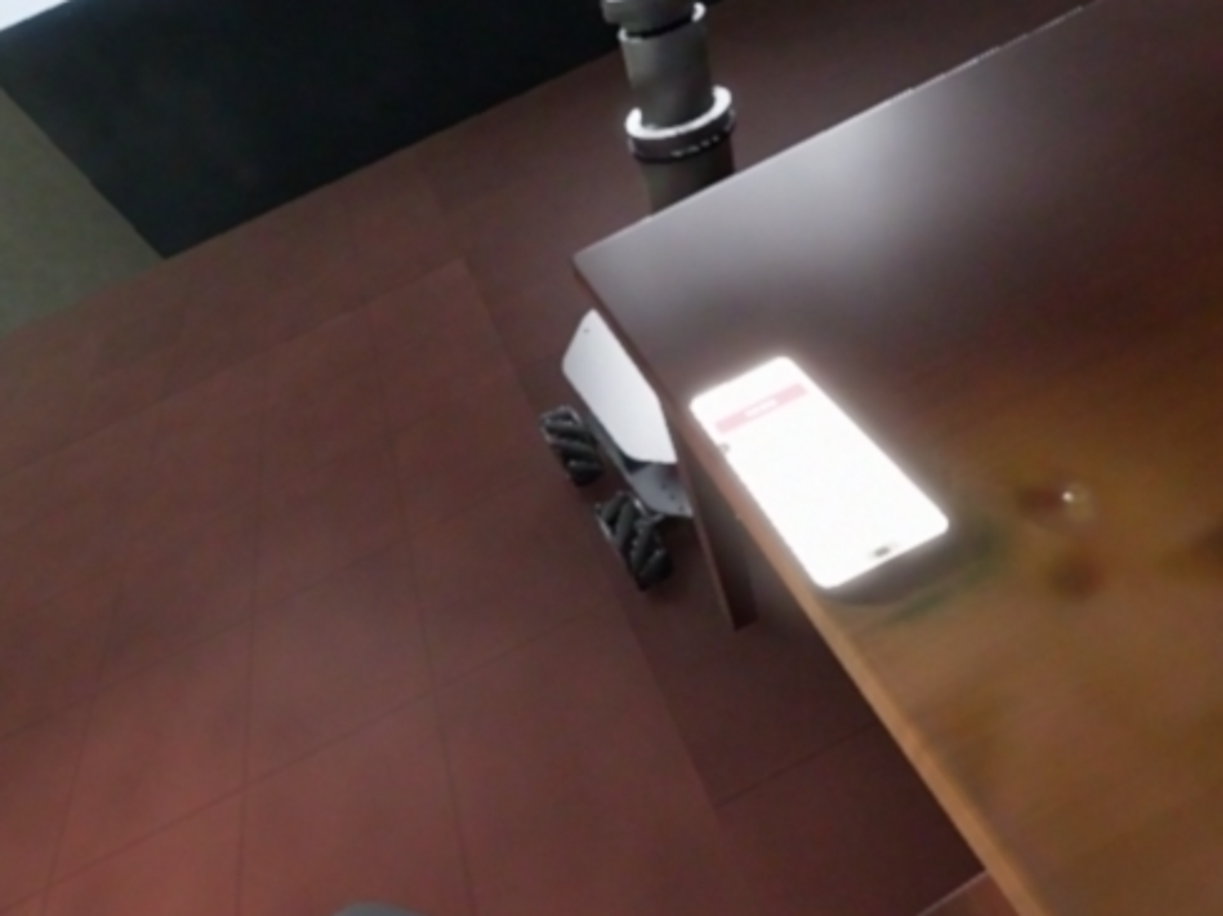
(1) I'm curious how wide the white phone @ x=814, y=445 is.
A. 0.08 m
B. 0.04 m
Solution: A. 0.08 m
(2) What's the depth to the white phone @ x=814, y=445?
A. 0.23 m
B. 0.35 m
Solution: B. 0.35 m
